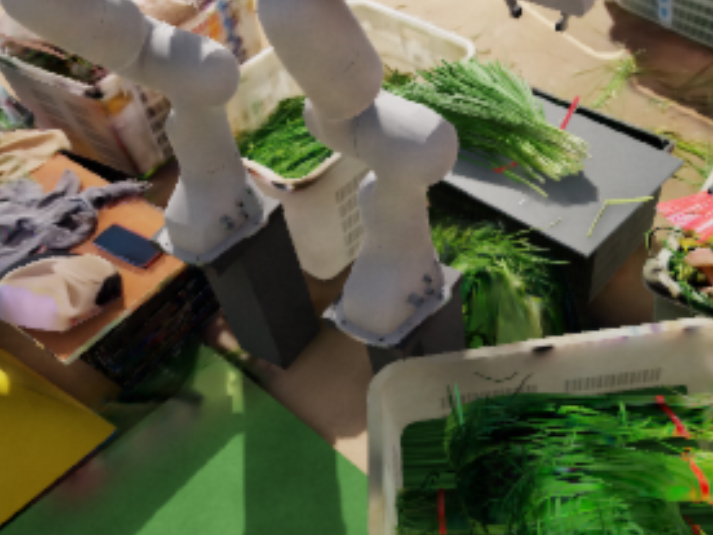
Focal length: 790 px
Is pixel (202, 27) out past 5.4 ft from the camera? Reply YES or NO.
YES.

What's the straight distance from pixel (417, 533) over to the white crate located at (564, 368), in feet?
About 1.3 ft.

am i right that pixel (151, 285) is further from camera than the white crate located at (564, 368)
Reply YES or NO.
YES.

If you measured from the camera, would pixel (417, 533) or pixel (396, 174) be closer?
Pixel (396, 174).

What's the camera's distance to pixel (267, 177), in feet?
About 6.0 ft.

